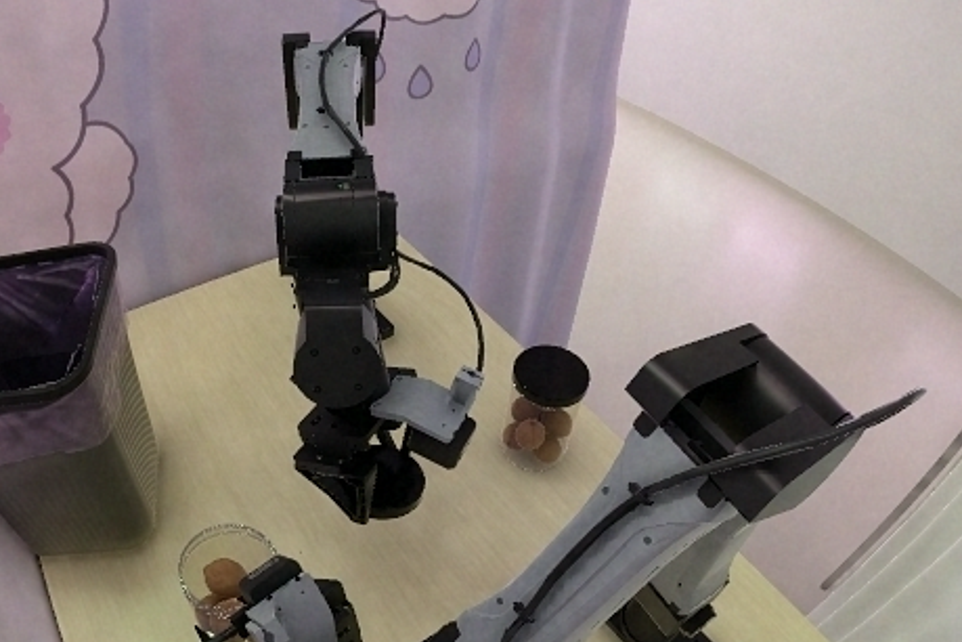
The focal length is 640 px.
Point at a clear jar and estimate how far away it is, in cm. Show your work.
Pixel: (535, 424)
Opposite edges: (503, 420), (569, 440)
Size in the image = √((569 − 503)² + (440 − 420)²) = 69 px
Actual size ≈ 8.0 cm
Depth = focal length × actual size / size in the image = 640 × 8.0 / 69 = 74.2 cm
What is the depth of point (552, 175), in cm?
138.5
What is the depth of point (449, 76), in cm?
106.7
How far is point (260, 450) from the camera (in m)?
0.756
